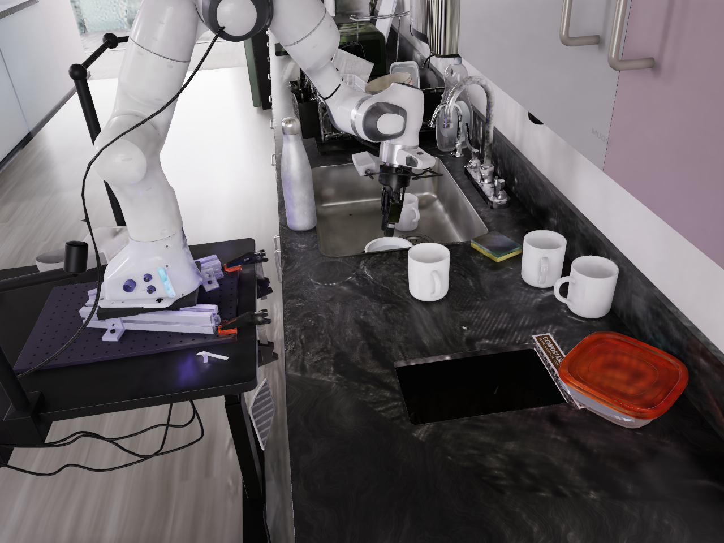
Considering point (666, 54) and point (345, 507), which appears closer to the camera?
point (666, 54)

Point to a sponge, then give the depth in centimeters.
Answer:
[506, 250], 126.7 centimeters

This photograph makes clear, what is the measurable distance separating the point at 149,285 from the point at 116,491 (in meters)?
0.933

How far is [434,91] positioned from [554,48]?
1466mm

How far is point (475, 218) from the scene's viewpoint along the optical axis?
1470mm

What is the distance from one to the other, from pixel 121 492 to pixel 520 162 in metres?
1.524

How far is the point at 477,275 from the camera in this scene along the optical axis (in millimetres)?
1229

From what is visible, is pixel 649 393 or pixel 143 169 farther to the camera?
pixel 143 169

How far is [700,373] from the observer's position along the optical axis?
874 mm

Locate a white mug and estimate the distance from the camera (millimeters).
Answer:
(428, 276), 1120 millimeters

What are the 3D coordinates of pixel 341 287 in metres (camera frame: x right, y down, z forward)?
(-0.041, 0.032, 1.218)

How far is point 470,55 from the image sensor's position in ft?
2.825

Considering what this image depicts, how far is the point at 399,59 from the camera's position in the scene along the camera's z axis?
2797 millimetres

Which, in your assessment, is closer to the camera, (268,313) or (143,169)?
(143,169)

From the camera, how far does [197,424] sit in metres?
2.100

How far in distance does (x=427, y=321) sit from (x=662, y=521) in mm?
490

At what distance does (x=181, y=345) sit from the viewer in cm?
127.0

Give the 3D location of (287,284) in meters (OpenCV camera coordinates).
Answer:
(-0.152, 0.026, 1.239)

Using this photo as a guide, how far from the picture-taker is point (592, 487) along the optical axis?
31.06 inches
